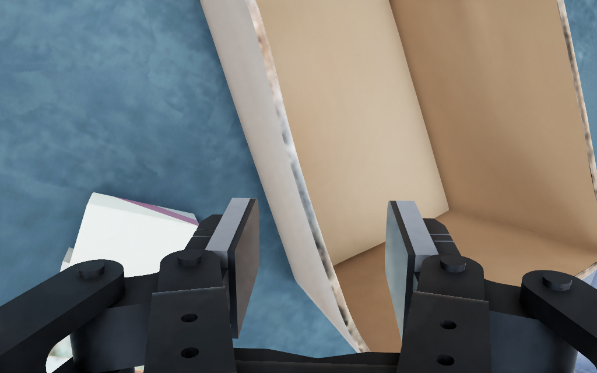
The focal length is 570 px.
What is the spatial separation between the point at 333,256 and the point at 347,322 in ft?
0.497

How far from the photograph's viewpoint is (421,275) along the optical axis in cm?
11.1

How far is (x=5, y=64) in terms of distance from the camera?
0.297m

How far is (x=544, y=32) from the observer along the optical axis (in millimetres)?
259

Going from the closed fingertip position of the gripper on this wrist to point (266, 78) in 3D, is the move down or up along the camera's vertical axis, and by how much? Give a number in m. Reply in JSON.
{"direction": "up", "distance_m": 0.055}

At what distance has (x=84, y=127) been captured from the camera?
0.315 m

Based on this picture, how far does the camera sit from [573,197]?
0.283 meters

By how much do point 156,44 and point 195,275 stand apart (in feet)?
0.794

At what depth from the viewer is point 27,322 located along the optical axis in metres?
0.095

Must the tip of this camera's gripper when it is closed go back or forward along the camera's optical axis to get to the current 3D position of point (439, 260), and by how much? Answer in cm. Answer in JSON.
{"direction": "back", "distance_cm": 3.9}

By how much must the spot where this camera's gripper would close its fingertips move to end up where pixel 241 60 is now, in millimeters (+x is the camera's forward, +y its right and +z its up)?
(119, -34, 75)

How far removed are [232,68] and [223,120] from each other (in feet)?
0.140

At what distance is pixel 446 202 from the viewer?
405 mm

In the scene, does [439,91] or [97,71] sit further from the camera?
[439,91]

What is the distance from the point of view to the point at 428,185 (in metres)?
0.398

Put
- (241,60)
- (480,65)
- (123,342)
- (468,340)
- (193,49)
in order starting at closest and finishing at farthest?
(468,340)
(123,342)
(241,60)
(480,65)
(193,49)

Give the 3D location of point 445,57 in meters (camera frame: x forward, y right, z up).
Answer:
(0.336, 0.087, 0.076)

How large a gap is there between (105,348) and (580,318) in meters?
0.087

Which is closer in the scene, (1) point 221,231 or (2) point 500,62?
(1) point 221,231

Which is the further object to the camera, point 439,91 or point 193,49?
point 439,91

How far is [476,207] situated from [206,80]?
189mm

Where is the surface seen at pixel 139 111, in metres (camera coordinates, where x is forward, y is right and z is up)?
(0.325, -0.091, 0.043)

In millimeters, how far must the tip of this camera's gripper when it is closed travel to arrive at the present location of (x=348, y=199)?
222

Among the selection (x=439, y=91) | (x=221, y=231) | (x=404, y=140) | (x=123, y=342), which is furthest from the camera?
(x=404, y=140)

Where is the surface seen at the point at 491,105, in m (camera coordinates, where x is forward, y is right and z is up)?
(0.315, 0.106, 0.045)

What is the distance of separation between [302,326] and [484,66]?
20.0 centimetres

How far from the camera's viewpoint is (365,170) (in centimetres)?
37.8
